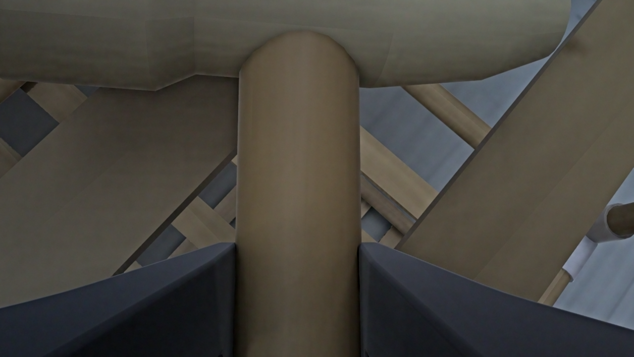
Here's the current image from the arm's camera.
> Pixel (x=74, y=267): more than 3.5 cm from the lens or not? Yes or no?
Yes
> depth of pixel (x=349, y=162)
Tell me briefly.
Measured from the camera, pixel (x=349, y=162) is 6.7 cm away.
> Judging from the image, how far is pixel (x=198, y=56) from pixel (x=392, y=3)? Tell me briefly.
The vector from pixel (x=198, y=56) to pixel (x=392, y=3) has a length of 2.3 cm.
